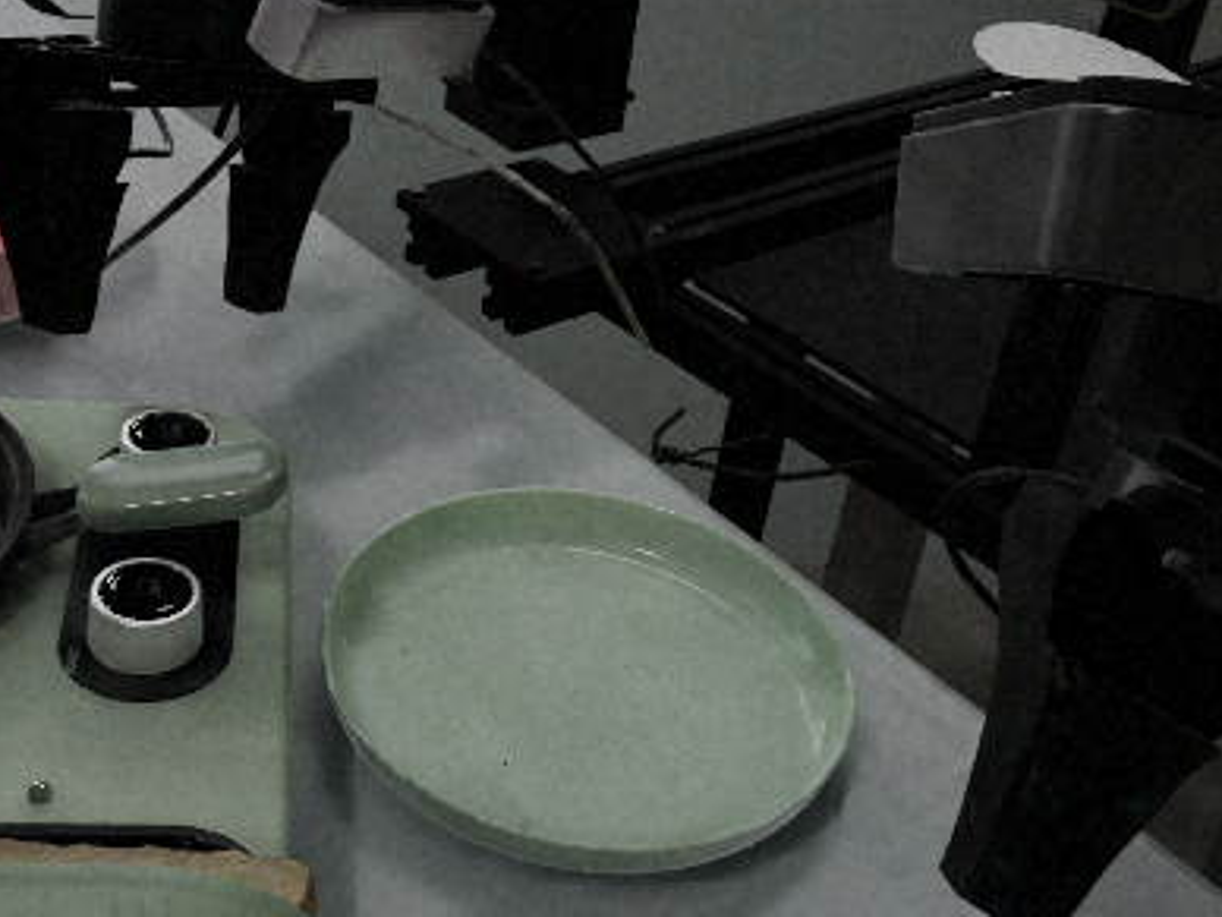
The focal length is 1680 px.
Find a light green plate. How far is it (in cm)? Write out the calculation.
Position in the image: (442, 675)
Endpoints: (325, 680), (849, 680)
Apparent span = 849 - 325 = 524 px
Physical span: about 18.0 cm
Distance = focal length * physical span / apparent span = 1680 * 18.0 / 524 = 57.7 cm
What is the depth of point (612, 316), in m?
1.016
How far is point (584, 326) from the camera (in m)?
2.407
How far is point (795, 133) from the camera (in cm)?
115.7
